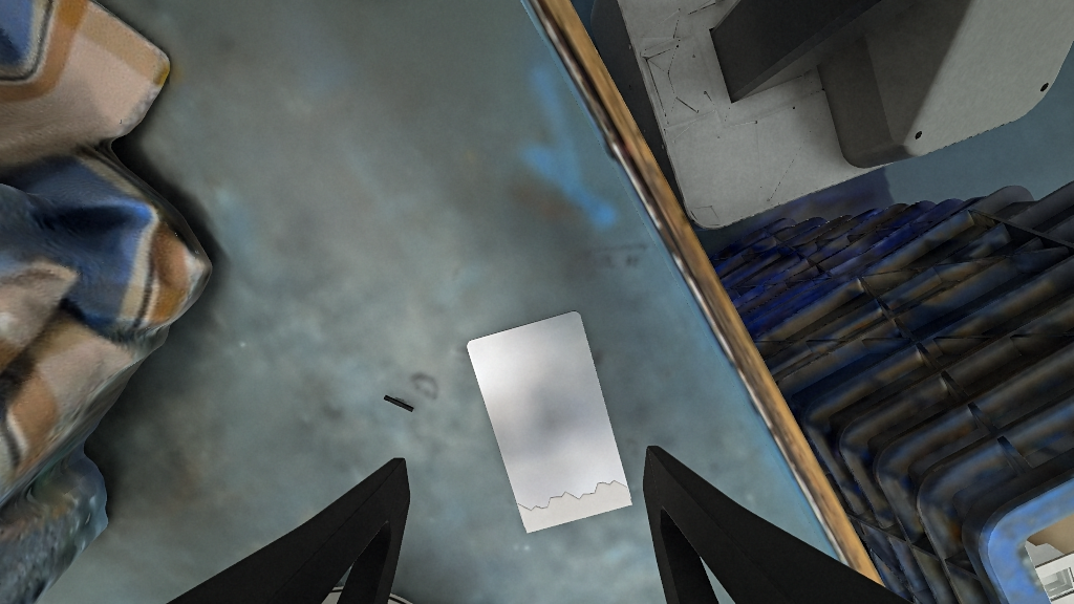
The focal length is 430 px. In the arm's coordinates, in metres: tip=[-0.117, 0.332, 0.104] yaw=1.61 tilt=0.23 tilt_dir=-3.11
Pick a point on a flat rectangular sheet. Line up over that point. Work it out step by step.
Flat rectangular sheet: pixel (540, 391)
Going straight down, the gripper lands at: (528, 378)
Offset right in the picture: about 0.005 m
Offset up in the picture: about -0.006 m
Picture right, in the arm's axes = (cos(yaw), sin(yaw)) = (cos(1.61), sin(1.61)) = (-0.039, 0.999)
Picture up, in the arm's axes = (-sin(yaw), cos(yaw)) = (-0.999, -0.039)
Move = offset right * picture right + offset up * picture up = 0.005 * (-0.039, 0.999) + (-0.006) * (-0.999, -0.039) = (0.006, 0.005) m
New position = tip + move = (-0.117, 0.332) + (0.006, 0.005) = (-0.111, 0.337) m
Length of the move = sqrt(0.006^2 + 0.005^2) = 0.008 m
Lined up before moving (within 0.02 m)? 0.008 < 0.02, so yes
